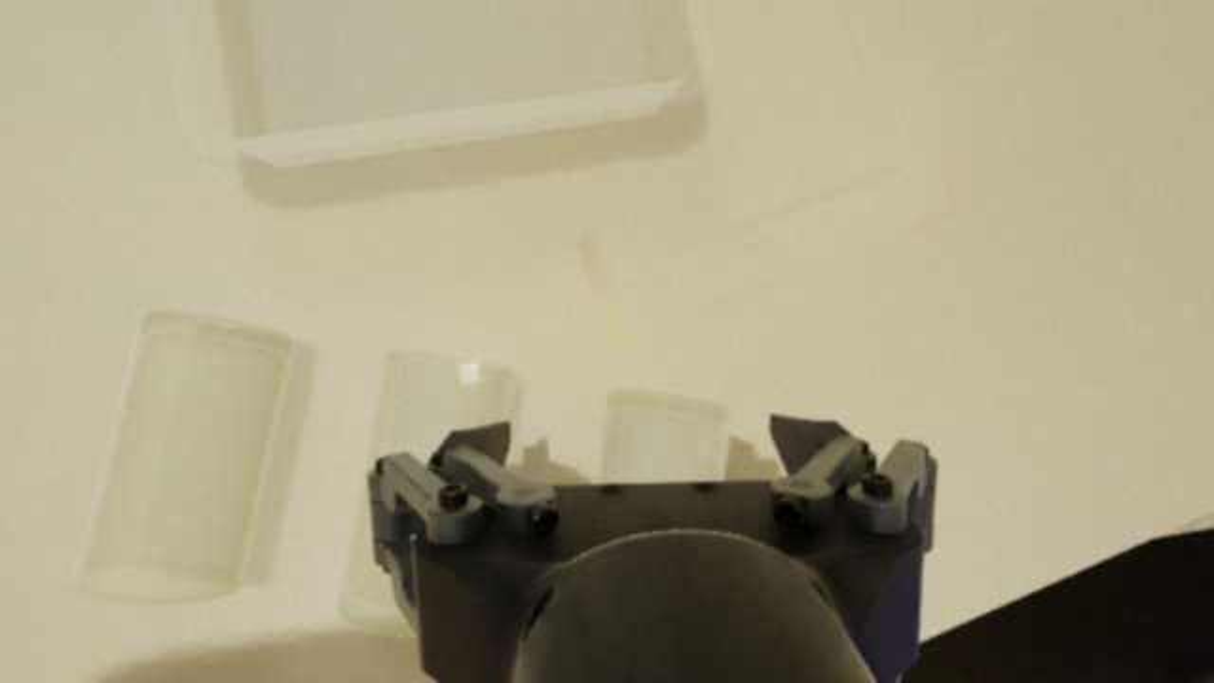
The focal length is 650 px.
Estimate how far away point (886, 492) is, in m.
0.12
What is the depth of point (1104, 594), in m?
0.63
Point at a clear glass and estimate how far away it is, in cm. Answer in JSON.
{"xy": [205, 393], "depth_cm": 27.2}
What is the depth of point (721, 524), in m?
0.12
